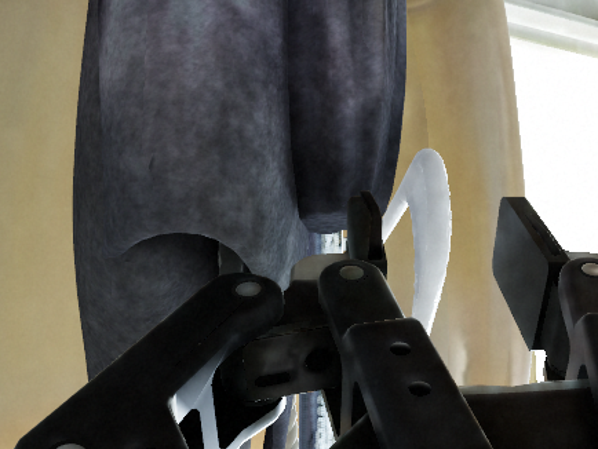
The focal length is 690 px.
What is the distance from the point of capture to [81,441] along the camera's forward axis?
0.272ft

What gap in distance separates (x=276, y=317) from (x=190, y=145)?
0.193 feet

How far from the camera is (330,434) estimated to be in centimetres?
35.6

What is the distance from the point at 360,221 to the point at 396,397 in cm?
6.9

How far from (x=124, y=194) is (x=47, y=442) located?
9.2cm

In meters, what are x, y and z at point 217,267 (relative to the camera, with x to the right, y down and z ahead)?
(-0.024, 0.013, 0.204)

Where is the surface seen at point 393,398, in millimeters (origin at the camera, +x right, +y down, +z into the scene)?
(12, 22, 85)

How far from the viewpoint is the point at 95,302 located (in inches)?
7.71

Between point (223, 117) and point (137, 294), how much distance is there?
0.185ft

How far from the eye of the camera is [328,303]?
11.6 cm

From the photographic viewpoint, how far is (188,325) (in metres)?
0.108

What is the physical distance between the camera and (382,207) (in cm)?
20.1

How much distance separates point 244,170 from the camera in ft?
0.544

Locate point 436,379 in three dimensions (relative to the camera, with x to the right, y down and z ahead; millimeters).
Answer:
(18, 21, 89)

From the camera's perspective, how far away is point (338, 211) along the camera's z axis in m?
0.193

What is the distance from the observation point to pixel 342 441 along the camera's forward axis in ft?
0.293
